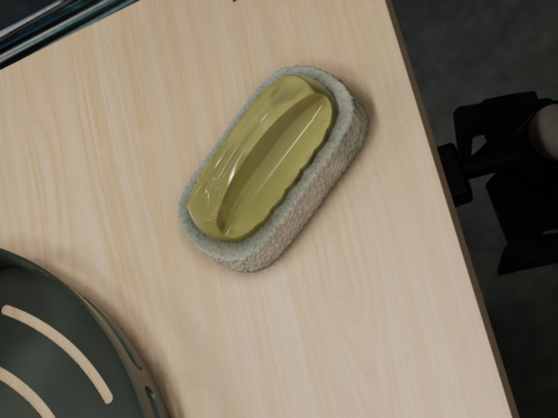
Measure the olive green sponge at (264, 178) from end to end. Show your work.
Physical size: about 13.5 cm
Opposite edges: (207, 256), (338, 78)
Apparent size = sqrt((338 - 207)^2 + (256 - 78)^2) = 221 px
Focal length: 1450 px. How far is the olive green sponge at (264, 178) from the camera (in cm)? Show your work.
Distance from the camera = focal length * physical size / apparent size = 1450 * 13.5 / 221 = 88.6 cm
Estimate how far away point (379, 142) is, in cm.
88.1
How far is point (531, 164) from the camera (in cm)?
102.7
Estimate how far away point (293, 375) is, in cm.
84.4
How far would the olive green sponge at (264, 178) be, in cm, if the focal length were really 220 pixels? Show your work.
Distance from the camera = focal length * physical size / apparent size = 220 * 13.5 / 221 = 13.4 cm
